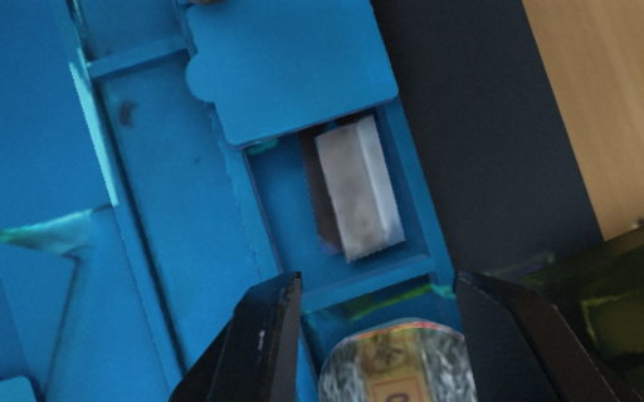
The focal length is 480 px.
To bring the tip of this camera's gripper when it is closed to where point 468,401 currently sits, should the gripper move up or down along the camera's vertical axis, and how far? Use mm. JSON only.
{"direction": "down", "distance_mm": 29}

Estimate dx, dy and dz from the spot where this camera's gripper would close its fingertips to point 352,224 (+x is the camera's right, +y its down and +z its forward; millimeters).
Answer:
(-4, -11, 27)

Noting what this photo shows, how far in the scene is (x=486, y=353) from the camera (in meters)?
0.087

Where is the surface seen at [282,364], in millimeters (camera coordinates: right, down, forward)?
(-6, 26, 75)

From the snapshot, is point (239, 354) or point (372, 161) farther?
point (372, 161)

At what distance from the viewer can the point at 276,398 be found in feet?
0.224

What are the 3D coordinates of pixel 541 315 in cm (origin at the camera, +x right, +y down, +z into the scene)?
(3.4, 1.8, 7.5)

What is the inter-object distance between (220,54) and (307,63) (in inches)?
0.90

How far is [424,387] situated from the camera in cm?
11.5

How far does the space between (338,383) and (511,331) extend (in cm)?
5.9

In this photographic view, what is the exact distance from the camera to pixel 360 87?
129 mm

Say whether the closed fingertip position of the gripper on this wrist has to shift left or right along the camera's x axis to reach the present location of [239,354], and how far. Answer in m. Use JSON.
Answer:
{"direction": "left", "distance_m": 0.025}

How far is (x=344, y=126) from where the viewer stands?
0.451 ft

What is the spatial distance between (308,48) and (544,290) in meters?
0.091

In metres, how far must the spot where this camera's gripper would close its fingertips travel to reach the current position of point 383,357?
0.022

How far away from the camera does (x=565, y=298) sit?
5.07 inches

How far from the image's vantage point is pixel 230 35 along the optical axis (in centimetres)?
12.6

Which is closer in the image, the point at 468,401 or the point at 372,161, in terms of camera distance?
the point at 468,401

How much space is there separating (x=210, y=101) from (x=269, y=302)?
0.215 feet

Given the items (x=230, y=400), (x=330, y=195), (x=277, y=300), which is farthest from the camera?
(x=330, y=195)

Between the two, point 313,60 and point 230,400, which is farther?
point 313,60

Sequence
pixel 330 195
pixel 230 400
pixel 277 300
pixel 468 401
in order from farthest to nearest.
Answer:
pixel 330 195 > pixel 468 401 > pixel 277 300 > pixel 230 400

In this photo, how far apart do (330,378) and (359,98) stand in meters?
0.074

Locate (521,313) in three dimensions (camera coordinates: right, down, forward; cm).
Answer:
(3.2, 1.8, 7.6)

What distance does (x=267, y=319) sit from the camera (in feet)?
0.249

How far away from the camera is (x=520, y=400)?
0.072 metres

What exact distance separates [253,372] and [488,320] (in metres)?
0.044
